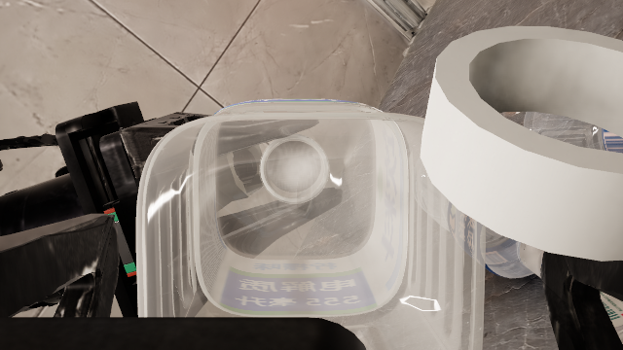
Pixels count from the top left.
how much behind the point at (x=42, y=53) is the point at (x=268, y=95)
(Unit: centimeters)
Approx. 13.0 centimetres

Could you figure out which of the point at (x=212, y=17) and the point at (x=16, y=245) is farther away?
The point at (x=212, y=17)

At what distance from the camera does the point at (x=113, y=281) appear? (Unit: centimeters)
Approx. 15.2 centimetres

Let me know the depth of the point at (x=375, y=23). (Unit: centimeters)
Approx. 99.8 centimetres

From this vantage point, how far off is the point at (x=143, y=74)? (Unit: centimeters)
Approx. 81.8 centimetres

